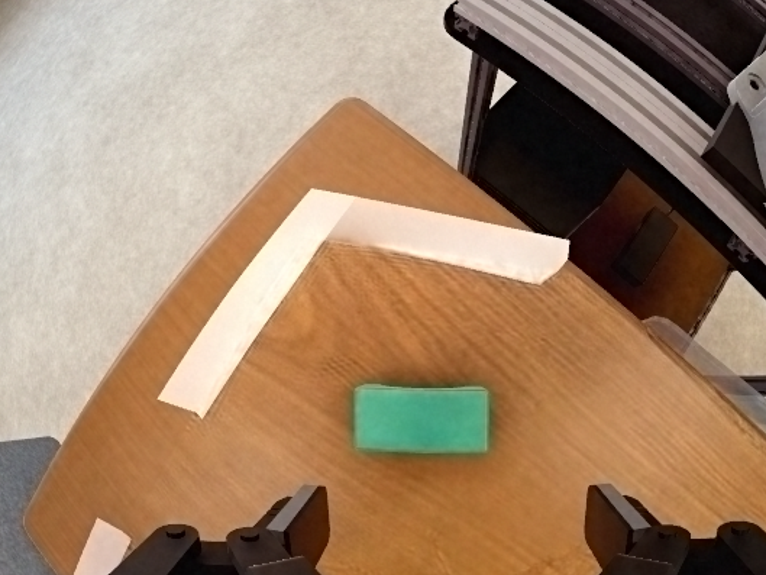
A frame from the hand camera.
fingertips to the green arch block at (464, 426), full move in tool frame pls right 0.004 m, then up 0.016 m, then forward 0.052 m
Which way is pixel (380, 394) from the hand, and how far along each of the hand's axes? left 0.033 m, then up 0.030 m, then forward 0.052 m
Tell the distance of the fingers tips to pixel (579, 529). 0.115 m
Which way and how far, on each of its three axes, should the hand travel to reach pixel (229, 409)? left 0.121 m, then up 0.012 m, then forward 0.076 m
